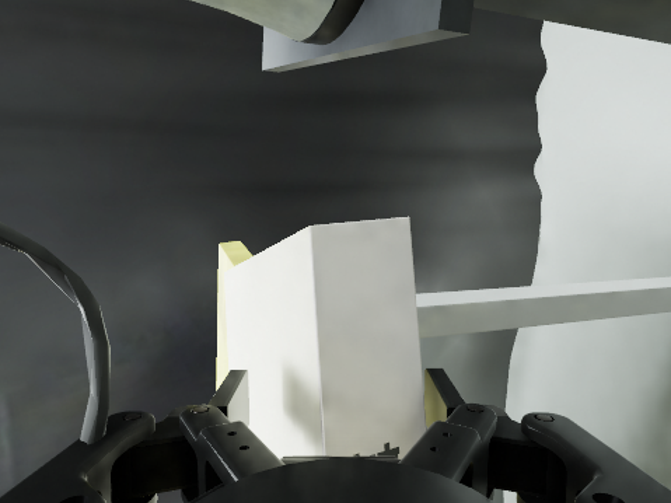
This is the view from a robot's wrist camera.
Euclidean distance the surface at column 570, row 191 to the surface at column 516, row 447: 100 centimeters
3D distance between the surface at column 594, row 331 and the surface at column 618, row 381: 10 centimeters
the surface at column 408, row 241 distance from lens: 18 centimeters
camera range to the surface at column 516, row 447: 14 centimeters
